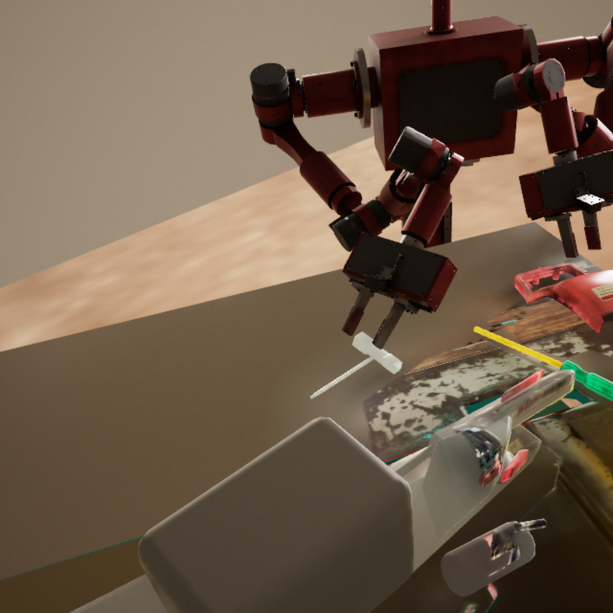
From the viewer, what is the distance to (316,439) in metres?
0.611

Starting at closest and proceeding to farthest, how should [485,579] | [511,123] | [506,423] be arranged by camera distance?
[485,579], [506,423], [511,123]

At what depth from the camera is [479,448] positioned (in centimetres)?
59.1

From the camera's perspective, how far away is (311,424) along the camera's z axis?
0.632 m

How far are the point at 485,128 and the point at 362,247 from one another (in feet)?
1.968

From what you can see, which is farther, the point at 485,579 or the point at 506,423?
the point at 506,423

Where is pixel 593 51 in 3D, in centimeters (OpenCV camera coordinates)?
(63.8, -56.8, 129.7)

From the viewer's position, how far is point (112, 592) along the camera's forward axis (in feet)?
1.776

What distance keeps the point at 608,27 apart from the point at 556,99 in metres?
0.482

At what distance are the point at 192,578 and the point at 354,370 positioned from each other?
457mm

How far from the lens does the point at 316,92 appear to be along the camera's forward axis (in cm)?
131.2

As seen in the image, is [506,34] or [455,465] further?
[506,34]

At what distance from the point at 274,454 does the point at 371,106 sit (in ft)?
3.236

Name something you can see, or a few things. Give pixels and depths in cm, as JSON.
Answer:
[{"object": "green screwdriver", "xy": [602, 387], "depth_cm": 79.4}, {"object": "red curved cover", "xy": [590, 306], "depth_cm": 85.0}]

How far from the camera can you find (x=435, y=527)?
21.58 inches

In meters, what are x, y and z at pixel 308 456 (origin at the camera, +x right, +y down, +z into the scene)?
(0.002, 0.152, 0.592)

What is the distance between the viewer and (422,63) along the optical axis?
4.084 ft

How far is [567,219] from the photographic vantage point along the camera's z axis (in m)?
0.981
